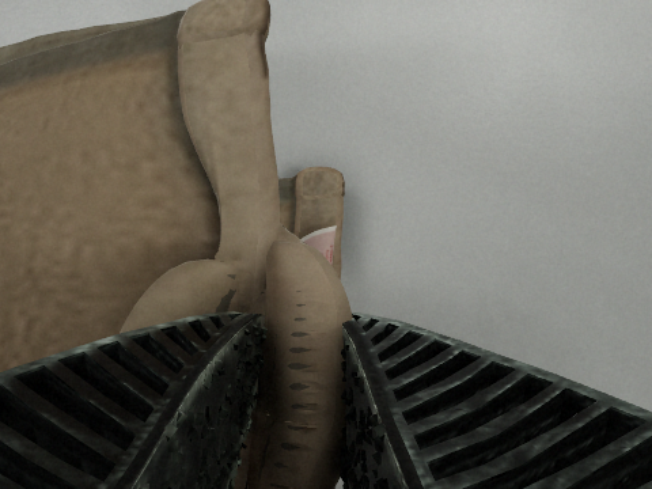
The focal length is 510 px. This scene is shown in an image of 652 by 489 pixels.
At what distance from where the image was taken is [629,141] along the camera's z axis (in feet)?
0.644

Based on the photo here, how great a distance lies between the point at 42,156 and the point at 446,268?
13.1 centimetres

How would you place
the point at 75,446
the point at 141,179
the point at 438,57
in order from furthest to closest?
1. the point at 438,57
2. the point at 141,179
3. the point at 75,446

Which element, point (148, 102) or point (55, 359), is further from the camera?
point (148, 102)

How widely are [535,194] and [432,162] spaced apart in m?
0.039

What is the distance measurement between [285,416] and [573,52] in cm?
20.1

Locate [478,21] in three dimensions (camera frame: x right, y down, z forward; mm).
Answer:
(61, -90, 208)

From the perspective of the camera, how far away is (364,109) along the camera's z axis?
196 mm

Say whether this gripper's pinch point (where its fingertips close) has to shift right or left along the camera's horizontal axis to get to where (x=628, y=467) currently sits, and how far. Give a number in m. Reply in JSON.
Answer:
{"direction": "right", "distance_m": 0.027}

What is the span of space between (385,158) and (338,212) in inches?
1.32

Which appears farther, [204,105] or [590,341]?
[590,341]

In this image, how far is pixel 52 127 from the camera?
95 mm

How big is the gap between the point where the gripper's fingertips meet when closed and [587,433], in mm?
40

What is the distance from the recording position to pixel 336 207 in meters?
0.173

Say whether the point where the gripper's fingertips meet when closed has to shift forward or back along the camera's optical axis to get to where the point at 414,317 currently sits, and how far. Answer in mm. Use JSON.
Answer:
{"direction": "forward", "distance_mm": 104}

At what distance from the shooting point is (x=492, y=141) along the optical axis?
0.194 meters

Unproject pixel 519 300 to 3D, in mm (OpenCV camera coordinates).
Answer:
(67, 19, 179)

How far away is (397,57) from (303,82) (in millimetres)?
38

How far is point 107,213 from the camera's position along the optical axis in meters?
0.087

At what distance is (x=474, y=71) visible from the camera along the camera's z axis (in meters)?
0.202

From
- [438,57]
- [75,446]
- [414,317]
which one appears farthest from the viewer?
[438,57]

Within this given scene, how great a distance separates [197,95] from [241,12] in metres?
0.016

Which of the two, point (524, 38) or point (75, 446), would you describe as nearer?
point (75, 446)

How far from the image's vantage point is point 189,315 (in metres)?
0.063

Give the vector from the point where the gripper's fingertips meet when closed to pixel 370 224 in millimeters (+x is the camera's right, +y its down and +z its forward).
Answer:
(20, -23, 112)

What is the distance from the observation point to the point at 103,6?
204mm

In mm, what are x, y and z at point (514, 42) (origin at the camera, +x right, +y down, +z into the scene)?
(75, -80, 206)
